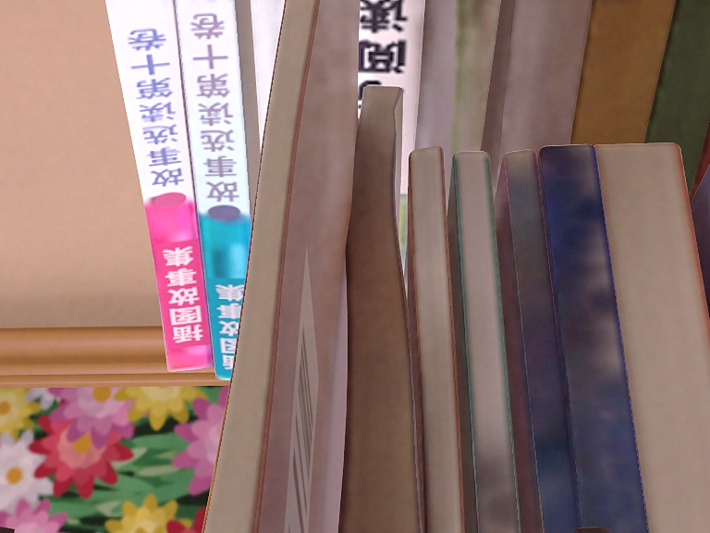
Could you estimate how far the dark blue book at 569,181 is from the camera (cm)? A rough figure will do. Format: JSON
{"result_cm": 20}

So is the point at 422,378 further from the camera than 50 cm, would you say? Format: JSON
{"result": false}

How far is the point at 677,389 from me, looking through this camera (cm)? A rough figure will do. Format: JSON
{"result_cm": 19}

What distance separates the point at 693,487 from the camera (cm)? A rough figure will do. Format: JSON
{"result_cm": 18}

How far would I have to move to get from the point at 116,386 to the dark blue book at 569,181 in a straight line (cm)? A rough figure will do. Format: JSON
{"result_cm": 80}

Distance of the point at 116,386 from the lens (cm)? A rough figure will do. Format: JSON
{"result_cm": 95}

